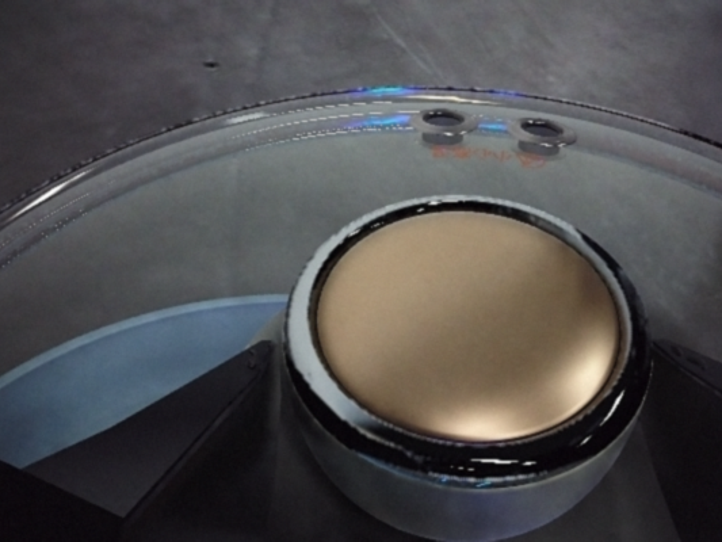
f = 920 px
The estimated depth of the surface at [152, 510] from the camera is 71 mm.
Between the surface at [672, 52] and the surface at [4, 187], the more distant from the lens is the surface at [672, 52].
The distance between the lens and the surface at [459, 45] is 417 mm.
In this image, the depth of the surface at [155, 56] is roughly 368 mm.
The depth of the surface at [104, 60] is 360 mm.
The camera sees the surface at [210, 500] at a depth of 86 mm.
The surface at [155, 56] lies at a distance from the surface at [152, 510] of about 322 mm.
